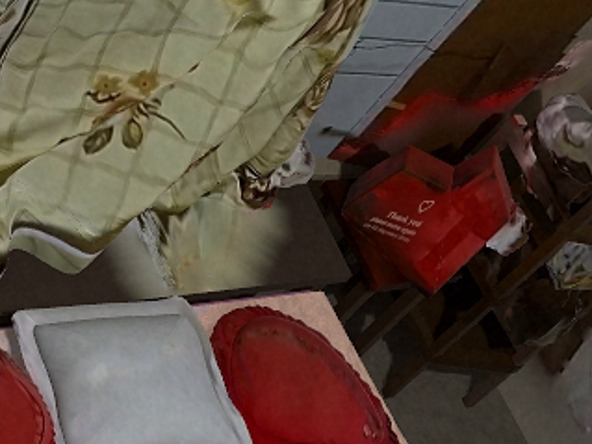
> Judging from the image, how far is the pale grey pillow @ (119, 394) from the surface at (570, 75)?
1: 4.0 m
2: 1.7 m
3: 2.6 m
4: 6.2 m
2: 1.7 m
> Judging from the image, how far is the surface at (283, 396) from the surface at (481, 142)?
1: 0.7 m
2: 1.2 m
2: 1.2 m
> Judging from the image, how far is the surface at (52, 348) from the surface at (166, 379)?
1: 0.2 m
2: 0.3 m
1: 0.2 m
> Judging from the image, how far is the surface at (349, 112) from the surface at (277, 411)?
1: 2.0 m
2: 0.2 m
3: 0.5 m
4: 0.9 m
4: 0.9 m
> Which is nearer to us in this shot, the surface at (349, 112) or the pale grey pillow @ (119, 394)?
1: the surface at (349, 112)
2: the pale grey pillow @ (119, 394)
2: the pale grey pillow @ (119, 394)
